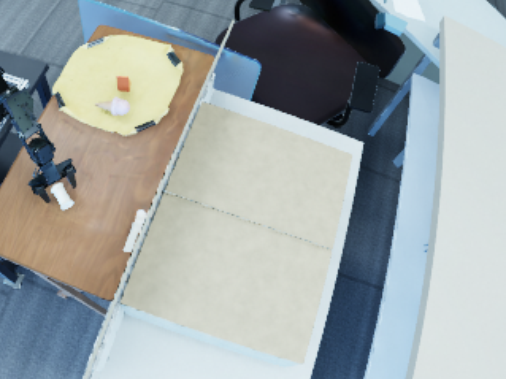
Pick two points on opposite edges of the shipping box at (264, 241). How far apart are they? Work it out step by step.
Physical span ~ 37.5 cm
Edge pixels: (158, 205), (328, 264)
Span in the image = sqrt((328 - 158)**2 + (264 - 205)**2) = 180 px
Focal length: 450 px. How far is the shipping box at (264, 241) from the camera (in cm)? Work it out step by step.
Distance = focal length * physical span / span in the image = 450 * 37.5 / 180 = 93.8 cm
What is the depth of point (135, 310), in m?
0.858
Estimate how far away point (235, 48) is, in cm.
148.0
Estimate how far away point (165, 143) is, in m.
1.015
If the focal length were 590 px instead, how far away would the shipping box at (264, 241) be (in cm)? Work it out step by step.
Distance = focal length * physical span / span in the image = 590 * 37.5 / 180 = 122.9 cm
